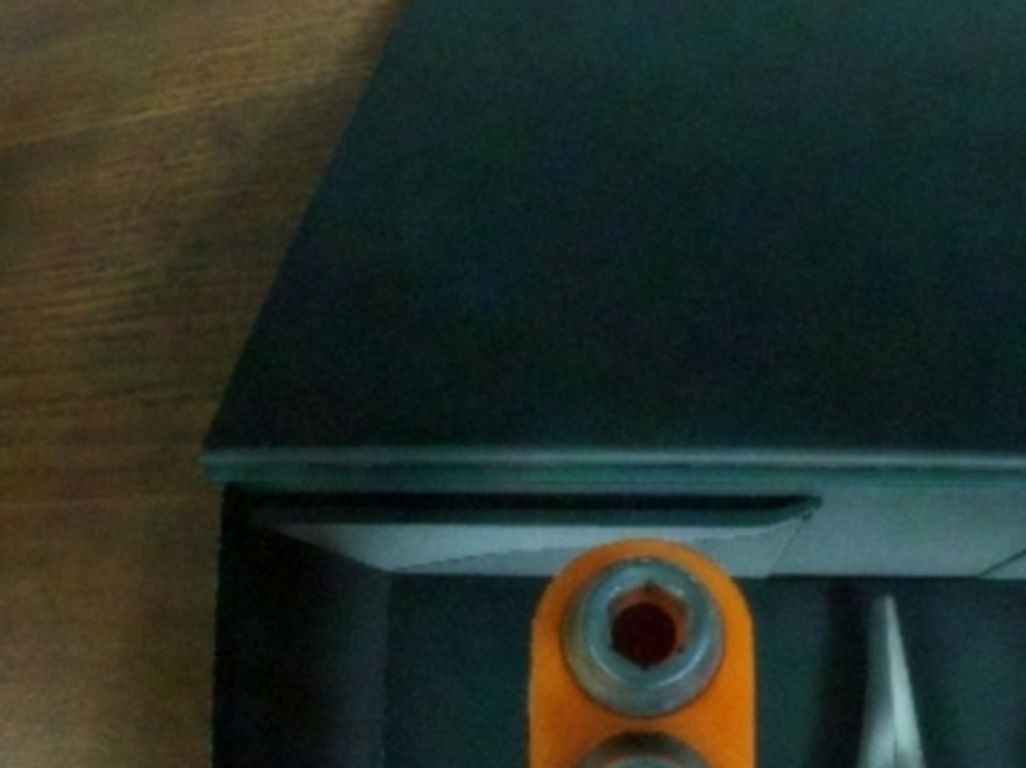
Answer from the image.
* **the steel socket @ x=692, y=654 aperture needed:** 1.1 cm
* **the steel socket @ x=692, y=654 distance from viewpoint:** 6.5 cm
